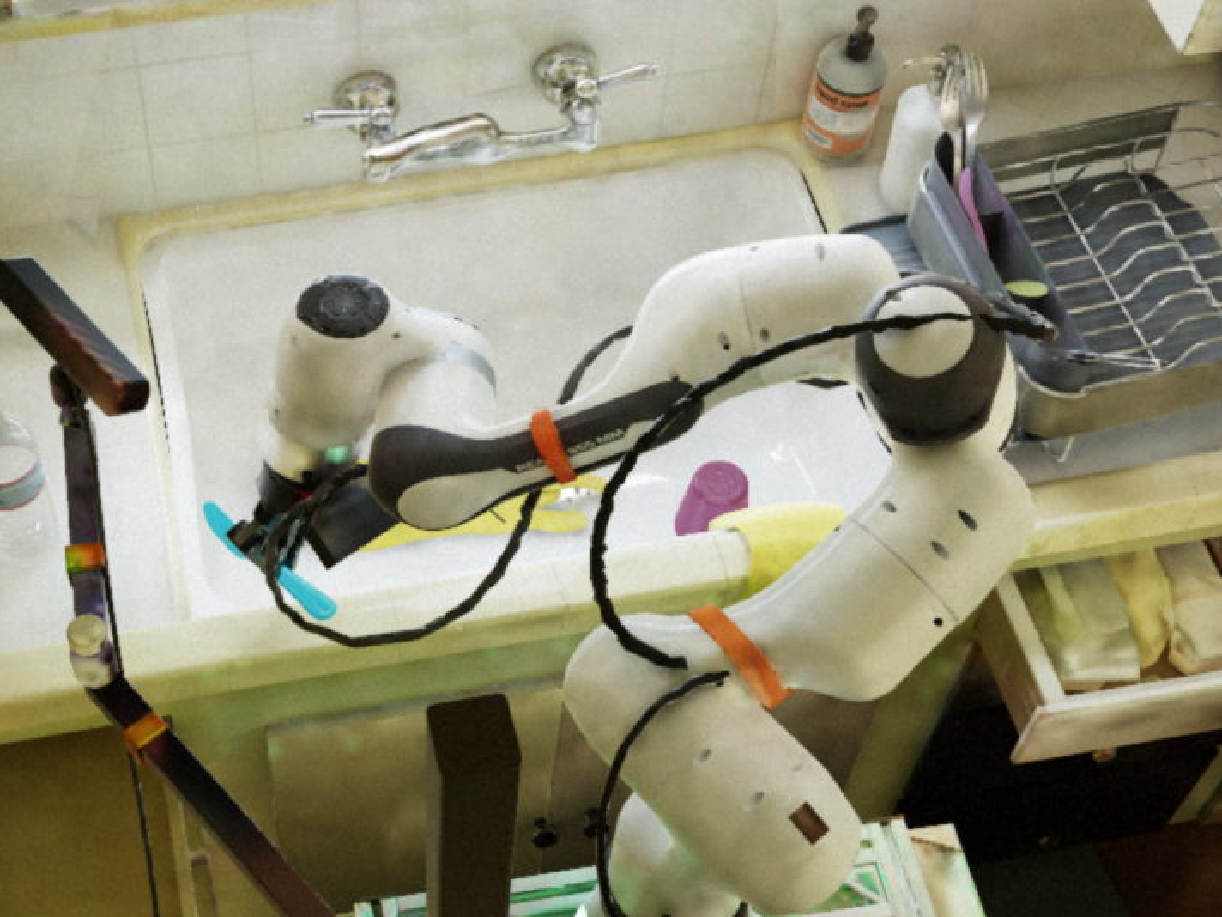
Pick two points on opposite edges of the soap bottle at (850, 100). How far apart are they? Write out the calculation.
Real size ≈ 7.4 cm
Endpoints: (810, 90), (878, 107)
Size in the image = √((878 - 810)² + (107 - 90)²) = 70 px
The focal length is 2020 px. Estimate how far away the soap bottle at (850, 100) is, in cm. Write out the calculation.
Depth = focal length · real size / size in the image = 2020 · 7.4 / 70 = 213.5 cm
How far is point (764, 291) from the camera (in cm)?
149.8
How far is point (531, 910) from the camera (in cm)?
176.1
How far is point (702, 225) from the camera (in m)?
2.24
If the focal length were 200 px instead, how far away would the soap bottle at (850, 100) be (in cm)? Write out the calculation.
Depth = focal length · real size / size in the image = 200 · 7.4 / 70 = 21.1 cm
